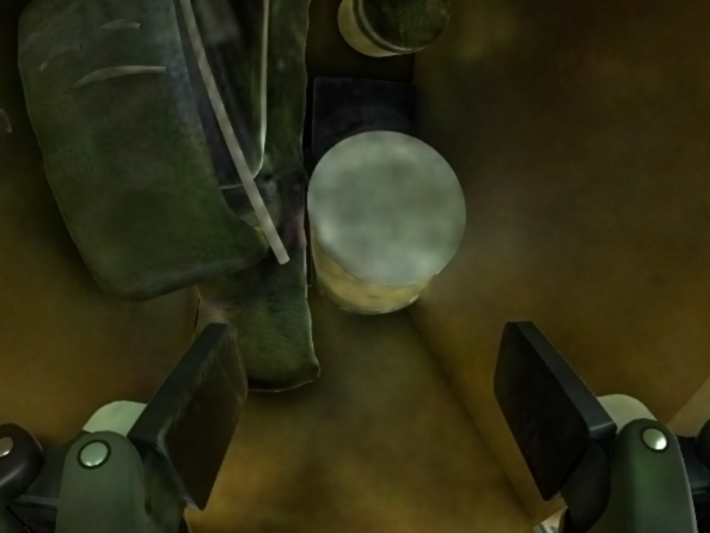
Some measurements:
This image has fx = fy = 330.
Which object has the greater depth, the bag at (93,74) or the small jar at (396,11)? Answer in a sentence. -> Comparing the bag at (93,74) with the small jar at (396,11), the object at greater depth is the small jar.
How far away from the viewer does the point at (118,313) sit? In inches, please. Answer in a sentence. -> The point at (118,313) is at a depth of 4.1 in.
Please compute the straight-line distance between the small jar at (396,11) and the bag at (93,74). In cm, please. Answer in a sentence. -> A straight line from the small jar at (396,11) to the bag at (93,74) would be 14.3 cm long.
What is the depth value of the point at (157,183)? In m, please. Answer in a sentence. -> In camera coordinates, the point at (157,183) has a depth of 0.066 m.
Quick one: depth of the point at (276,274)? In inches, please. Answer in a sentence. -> Relative to the camera, the point at (276,274) sits at a depth of 8.6 in.
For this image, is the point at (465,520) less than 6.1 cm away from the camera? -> No.
